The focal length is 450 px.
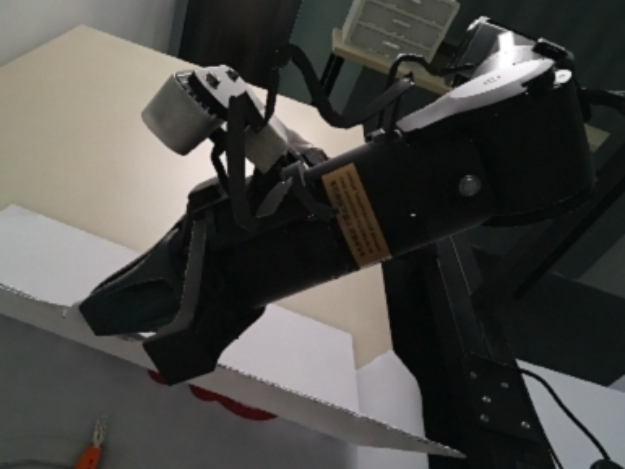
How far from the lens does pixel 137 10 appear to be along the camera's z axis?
51.97 inches

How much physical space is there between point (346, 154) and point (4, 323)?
38.1cm

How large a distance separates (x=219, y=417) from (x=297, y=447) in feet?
0.261

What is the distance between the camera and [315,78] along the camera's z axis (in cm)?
17.6

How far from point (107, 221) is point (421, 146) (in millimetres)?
480

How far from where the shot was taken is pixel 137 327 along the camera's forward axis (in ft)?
0.770

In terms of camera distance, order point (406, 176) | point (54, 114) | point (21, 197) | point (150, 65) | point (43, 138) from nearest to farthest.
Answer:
point (406, 176), point (21, 197), point (43, 138), point (54, 114), point (150, 65)

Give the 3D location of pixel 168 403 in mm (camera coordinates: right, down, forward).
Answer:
(-136, 157, 414)

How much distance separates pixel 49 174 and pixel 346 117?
55.5 cm

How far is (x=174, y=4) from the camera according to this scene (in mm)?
1716

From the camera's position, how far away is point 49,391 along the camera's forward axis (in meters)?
0.379

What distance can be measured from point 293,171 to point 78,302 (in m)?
0.143

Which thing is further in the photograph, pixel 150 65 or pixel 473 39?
pixel 150 65

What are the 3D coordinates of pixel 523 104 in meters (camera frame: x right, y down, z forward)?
(0.081, -0.051, 0.180)

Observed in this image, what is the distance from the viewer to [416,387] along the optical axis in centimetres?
55.0

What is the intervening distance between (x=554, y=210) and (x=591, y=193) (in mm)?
16

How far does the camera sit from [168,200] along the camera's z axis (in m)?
0.635

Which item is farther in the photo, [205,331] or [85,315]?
[85,315]

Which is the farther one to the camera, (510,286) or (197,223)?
(510,286)

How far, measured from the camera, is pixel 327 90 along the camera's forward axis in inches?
63.03

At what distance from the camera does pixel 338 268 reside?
209 millimetres

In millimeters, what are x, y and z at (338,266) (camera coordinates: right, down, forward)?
(11, 15, 208)

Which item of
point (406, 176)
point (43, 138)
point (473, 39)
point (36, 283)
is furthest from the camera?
point (43, 138)
